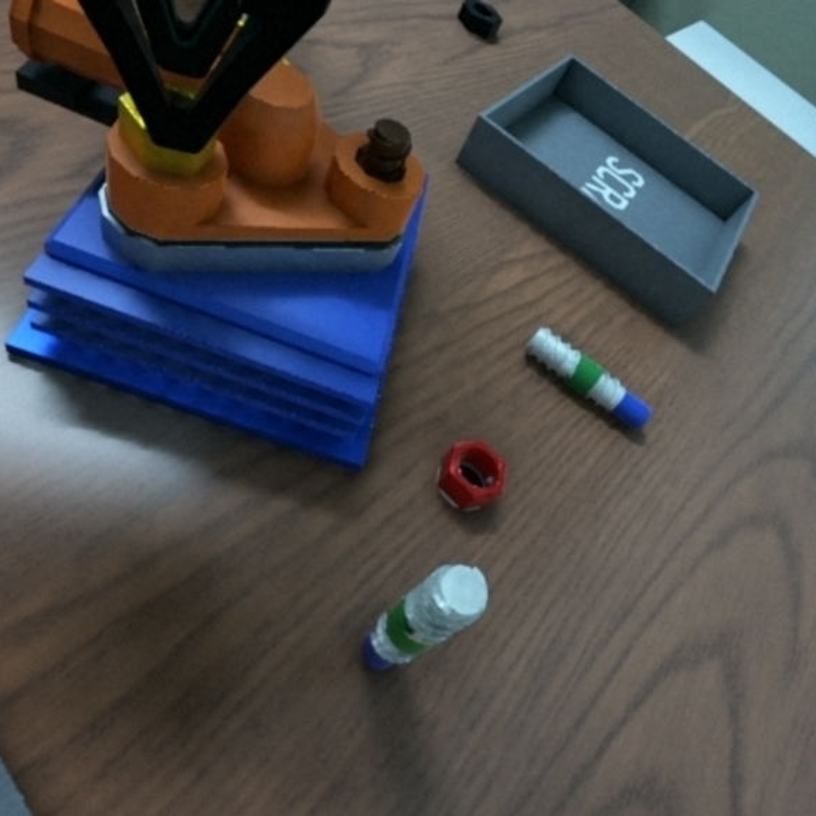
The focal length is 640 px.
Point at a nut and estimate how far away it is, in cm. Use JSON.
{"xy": [485, 14], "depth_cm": 63.7}
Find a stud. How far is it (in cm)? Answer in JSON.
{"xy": [404, 631], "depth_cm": 22.4}
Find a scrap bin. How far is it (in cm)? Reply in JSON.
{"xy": [629, 169], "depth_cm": 58.0}
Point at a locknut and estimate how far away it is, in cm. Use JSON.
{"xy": [480, 458], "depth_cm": 33.0}
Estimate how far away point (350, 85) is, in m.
0.498
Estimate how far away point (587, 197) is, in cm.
45.4
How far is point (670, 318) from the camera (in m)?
0.475
